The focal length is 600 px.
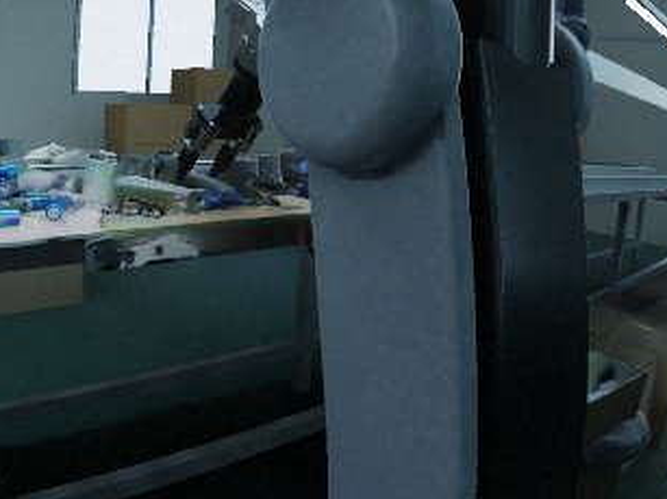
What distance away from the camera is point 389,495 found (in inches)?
14.83

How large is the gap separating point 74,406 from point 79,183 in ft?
2.546

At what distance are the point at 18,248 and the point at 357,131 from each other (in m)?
0.350

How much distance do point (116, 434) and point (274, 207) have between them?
96.2 centimetres

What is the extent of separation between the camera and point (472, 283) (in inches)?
13.33

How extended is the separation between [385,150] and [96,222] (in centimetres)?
37.8

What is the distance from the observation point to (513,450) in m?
0.360

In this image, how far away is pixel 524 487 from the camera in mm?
378

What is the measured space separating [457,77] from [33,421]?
58.87 inches

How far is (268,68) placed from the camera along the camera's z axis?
1.219 ft

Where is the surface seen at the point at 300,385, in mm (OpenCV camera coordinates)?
(-94, 407, 1777)

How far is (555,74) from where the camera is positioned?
1.347 feet

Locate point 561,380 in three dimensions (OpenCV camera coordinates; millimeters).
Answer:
(166, 94, 410)

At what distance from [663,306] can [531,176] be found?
1.861m

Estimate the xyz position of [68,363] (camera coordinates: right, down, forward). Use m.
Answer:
(-0.854, 0.375, 1.801)

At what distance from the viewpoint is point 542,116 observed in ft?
1.278

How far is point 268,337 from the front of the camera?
2.223 m

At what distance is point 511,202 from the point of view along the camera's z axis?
353 mm
